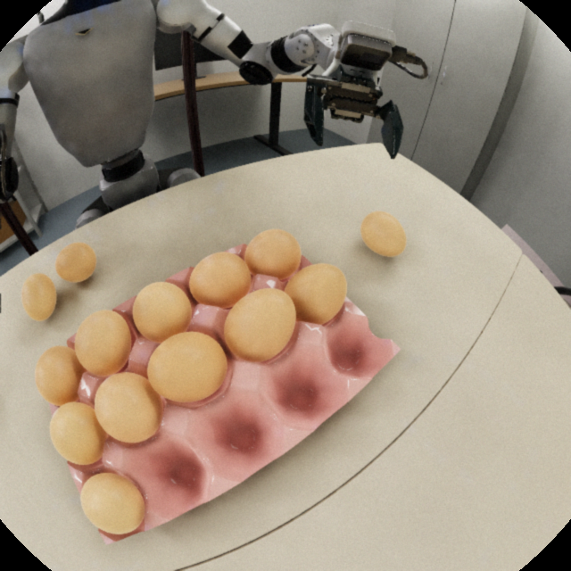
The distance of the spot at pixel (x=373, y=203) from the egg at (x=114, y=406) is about 35.6 cm.
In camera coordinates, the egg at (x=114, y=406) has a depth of 9.8 cm.
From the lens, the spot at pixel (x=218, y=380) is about 13.1 cm away.
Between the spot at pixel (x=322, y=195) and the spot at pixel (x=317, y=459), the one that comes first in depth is the spot at pixel (x=317, y=459).
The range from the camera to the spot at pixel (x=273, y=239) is 18.2 cm.
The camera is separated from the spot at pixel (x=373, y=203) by 32.8 cm.
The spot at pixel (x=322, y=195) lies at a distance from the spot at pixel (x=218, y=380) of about 27.7 cm.
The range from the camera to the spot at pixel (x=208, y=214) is 28.9 cm.
